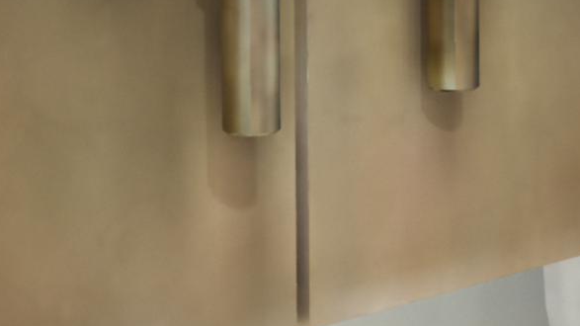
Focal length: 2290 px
Input: Can you estimate how far the surface at [545, 2] is from the surface at [263, 1]?
(A) 12.6 centimeters (B) 21.1 centimeters (C) 35.4 centimeters (D) 7.5 centimeters
Output: A
Input: Along the camera's optical axis, how much farther is the surface at [566, 22] than the surface at [263, 1]?
(A) 11.2 centimeters (B) 21.8 centimeters
Output: A
Input: What's the z-distance of the surface at [269, 89] from the camera?
(A) 75.6 centimeters (B) 46.0 centimeters (C) 124.4 centimeters
Output: B
Input: Camera distance of the surface at [108, 52]?
(A) 25.7 centimeters (B) 46.3 centimeters (C) 14.2 centimeters
Output: B
Input: Estimate the distance between the camera and the surface at [244, 300].
(A) 86.7 centimeters (B) 150.1 centimeters (C) 260.0 centimeters (D) 50.1 centimeters
Output: D
